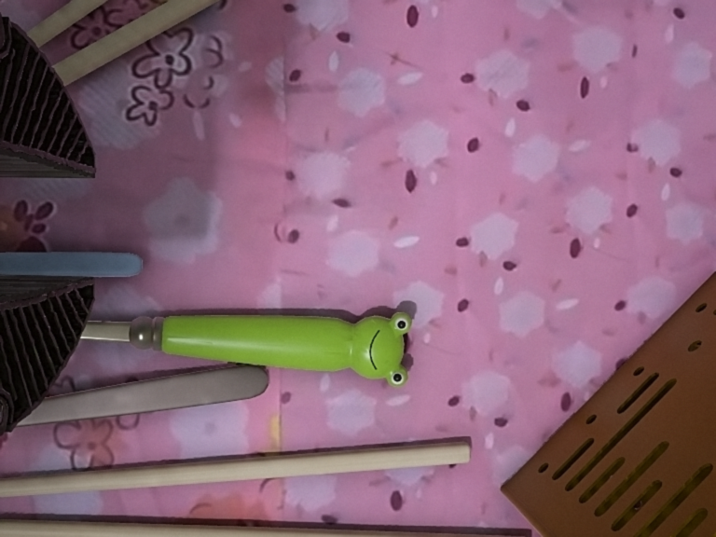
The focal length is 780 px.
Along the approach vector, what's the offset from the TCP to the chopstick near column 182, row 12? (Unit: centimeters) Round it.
6 centimeters.
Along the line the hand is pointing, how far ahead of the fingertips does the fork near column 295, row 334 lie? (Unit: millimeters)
59 millimeters.
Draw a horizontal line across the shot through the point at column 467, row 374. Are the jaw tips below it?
No.
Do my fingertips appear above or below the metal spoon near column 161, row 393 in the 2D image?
Above.
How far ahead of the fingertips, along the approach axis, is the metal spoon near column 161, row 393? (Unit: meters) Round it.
0.06 meters.
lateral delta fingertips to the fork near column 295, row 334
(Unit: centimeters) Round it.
Right: 5 centimeters.
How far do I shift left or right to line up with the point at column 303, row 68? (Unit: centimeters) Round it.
Right: 5 centimeters.
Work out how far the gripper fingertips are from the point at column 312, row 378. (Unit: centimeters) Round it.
10 centimeters.
